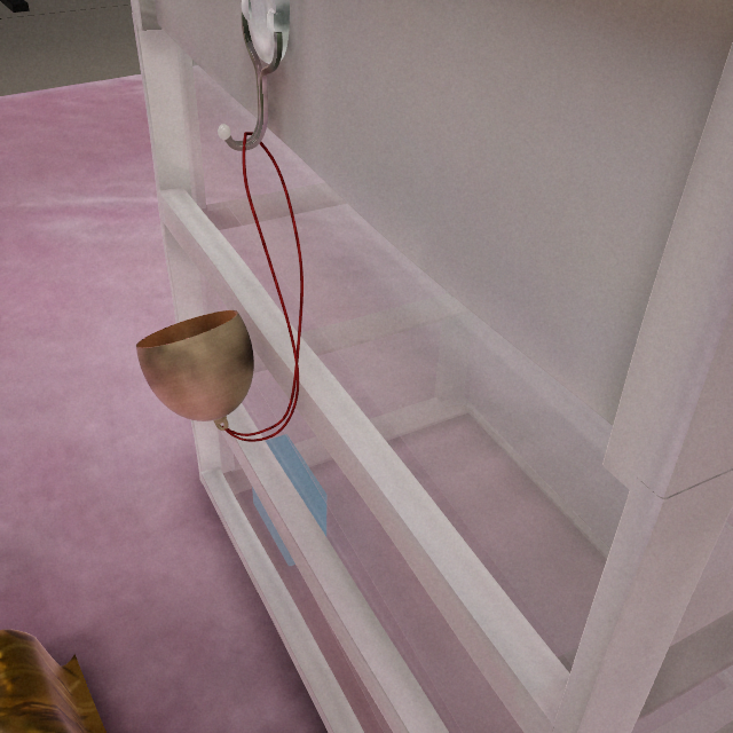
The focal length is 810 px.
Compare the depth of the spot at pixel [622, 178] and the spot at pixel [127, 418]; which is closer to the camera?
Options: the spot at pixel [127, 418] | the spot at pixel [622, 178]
the spot at pixel [622, 178]
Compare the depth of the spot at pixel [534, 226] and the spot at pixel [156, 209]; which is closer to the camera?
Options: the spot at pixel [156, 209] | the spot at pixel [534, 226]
the spot at pixel [534, 226]
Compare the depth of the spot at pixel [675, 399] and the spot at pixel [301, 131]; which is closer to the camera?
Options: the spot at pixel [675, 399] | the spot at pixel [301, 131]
the spot at pixel [675, 399]
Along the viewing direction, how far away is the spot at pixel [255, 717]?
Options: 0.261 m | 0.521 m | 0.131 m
0.261 m
